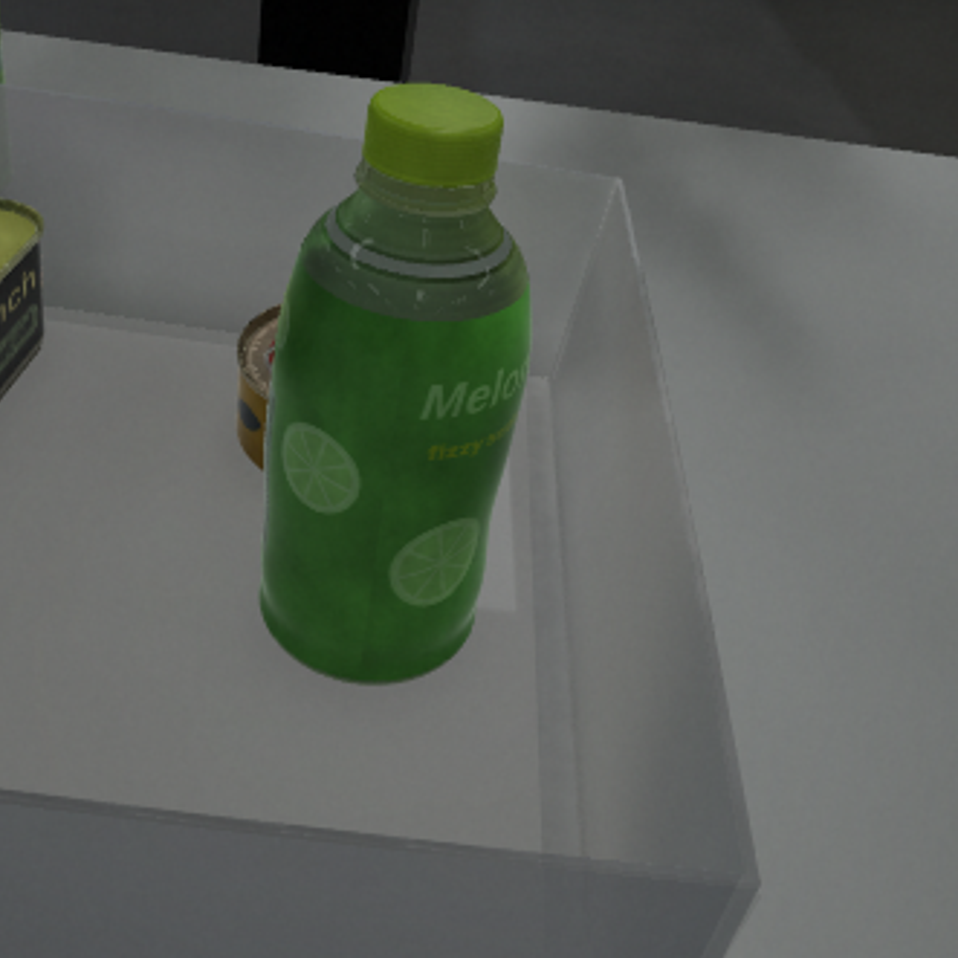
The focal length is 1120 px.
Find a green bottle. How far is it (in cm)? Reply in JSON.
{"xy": [383, 600], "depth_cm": 27.8}
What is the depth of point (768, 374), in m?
0.465
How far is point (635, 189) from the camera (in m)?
0.610
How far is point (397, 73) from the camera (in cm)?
114.4
